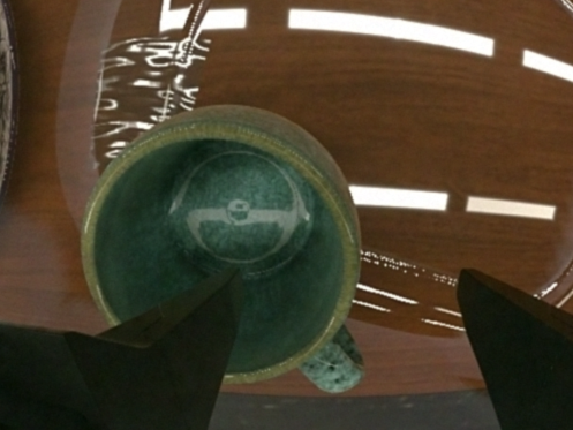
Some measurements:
Q: Tell me by how much the spot at [270, 221] is farther from the camera than the spot at [186, 318]. Answer in a sentence.
A: Along the depth axis, the spot at [270, 221] lies beyond the spot at [186, 318] by 11 cm.
Q: How far back from the lens is the spot at [213, 360]? Answer in a sentence.
A: The estimated depth of the spot at [213, 360] from the camera is 9 cm.
Q: The spot at [232, 137] to the spot at [230, 165], how far? Answer in a sentence.
A: distance from the spot at [232, 137] to the spot at [230, 165] is roughly 7 cm
